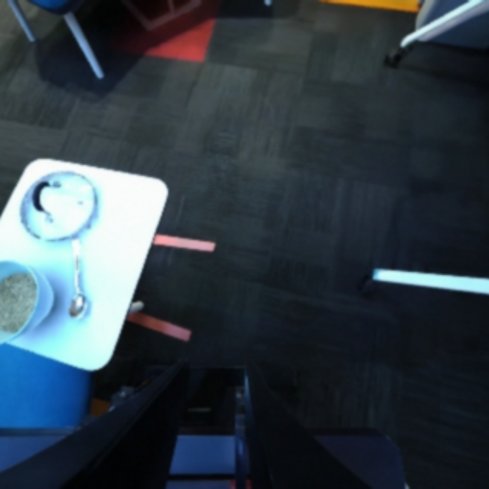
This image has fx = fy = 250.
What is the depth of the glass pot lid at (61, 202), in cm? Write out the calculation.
True size ≈ 16.8 cm
Opposite edges: (30, 235), (86, 178)
Apparent size = sqrt((86 - 30)^2 + (235 - 178)^2) = 80 px
Distance from the camera = focal length * true size / apparent size = 250 * 16.8 / 80 = 52.5 cm
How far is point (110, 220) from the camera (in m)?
0.549
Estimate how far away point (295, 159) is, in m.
1.274
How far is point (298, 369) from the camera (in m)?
1.028
